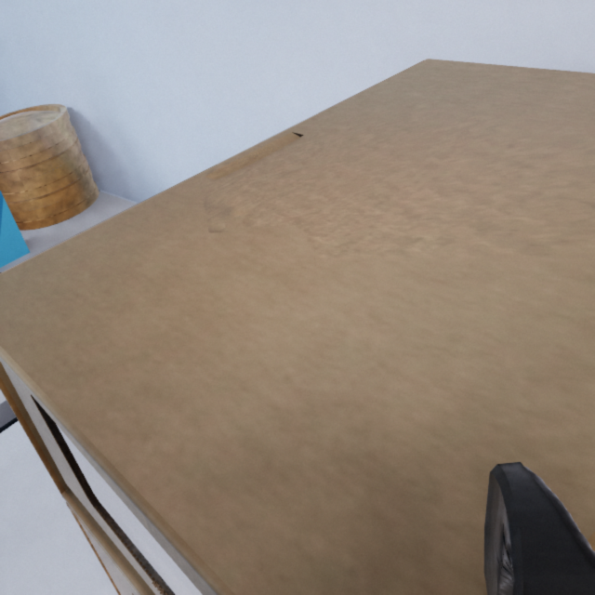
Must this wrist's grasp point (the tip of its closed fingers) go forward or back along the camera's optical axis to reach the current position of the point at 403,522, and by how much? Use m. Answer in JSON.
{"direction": "forward", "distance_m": 0.054}

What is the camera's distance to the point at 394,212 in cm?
29.7

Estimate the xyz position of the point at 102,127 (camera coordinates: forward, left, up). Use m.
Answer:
(1.068, 0.303, 0.264)

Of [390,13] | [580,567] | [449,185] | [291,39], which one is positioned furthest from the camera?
[291,39]

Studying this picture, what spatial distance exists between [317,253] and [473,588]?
15.8cm

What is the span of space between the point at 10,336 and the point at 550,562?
24.5 cm

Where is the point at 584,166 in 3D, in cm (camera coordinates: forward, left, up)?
(29.7, -12.4, 5.6)

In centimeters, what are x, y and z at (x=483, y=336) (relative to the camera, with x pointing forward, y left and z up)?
(21.7, -5.9, -1.2)

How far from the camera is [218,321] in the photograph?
255mm

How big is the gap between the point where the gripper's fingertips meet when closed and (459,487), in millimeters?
61

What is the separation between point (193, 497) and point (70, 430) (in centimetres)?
5.8

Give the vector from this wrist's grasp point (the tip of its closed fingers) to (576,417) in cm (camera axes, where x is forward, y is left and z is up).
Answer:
(7.0, -2.9, 0.2)

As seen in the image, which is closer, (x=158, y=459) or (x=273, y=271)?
(x=158, y=459)

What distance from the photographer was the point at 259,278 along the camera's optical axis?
27.4 centimetres

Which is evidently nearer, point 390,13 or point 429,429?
point 429,429

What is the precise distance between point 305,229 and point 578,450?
0.523 ft

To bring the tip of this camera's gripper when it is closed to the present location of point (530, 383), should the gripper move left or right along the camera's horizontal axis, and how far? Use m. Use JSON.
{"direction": "right", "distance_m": 0.022}

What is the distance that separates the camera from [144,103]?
941mm

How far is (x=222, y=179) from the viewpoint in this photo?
0.365 m

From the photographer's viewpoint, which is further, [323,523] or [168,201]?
[168,201]

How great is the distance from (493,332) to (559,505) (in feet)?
0.425

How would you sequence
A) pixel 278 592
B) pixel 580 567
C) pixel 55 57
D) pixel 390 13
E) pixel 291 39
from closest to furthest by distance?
1. pixel 580 567
2. pixel 278 592
3. pixel 390 13
4. pixel 291 39
5. pixel 55 57

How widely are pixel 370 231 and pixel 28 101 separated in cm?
111.0

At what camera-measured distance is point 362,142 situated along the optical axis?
0.369 m

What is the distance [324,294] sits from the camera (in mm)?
255

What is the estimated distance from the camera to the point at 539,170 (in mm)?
302

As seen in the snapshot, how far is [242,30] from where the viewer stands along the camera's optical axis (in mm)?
722
